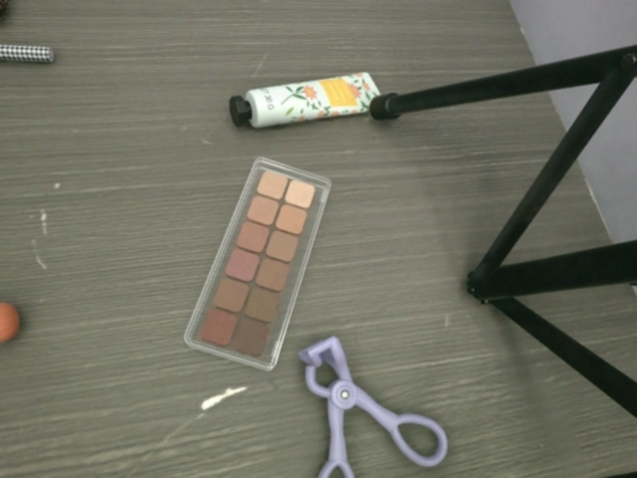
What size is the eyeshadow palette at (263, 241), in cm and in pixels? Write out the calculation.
True size ≈ 12.7 cm
Endpoints: (227, 358), (287, 165)
Apparent size = √((287 - 227)² + (358 - 165)²) = 202 px
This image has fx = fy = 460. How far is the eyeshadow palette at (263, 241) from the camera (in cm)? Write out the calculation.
Depth = focal length × true size / apparent size = 460 × 12.7 / 202 = 28.9 cm
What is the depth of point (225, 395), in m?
0.251
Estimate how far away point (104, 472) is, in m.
0.228
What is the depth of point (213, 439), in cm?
24.1
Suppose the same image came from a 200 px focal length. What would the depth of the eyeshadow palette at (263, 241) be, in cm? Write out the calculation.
Depth = focal length × true size / apparent size = 200 × 12.7 / 202 = 12.6 cm
